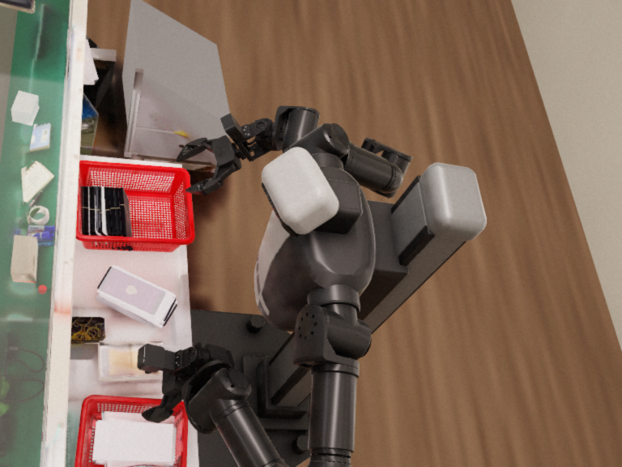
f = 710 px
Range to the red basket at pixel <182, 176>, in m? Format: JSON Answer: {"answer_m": 2.0}
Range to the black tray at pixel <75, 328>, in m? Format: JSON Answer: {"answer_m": 1.8}
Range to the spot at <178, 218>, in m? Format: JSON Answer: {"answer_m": 2.0}
